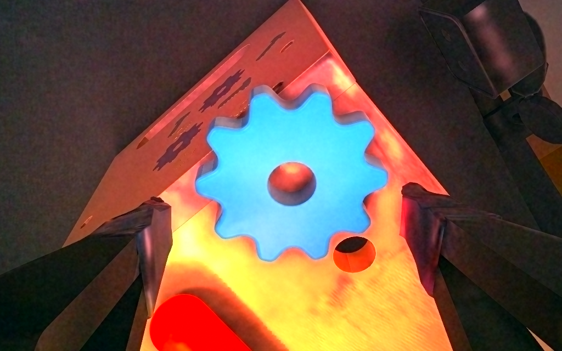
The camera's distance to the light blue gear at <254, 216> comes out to 155 mm.
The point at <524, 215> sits 318 mm from the camera.
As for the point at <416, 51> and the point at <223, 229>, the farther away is the point at <416, 51>.
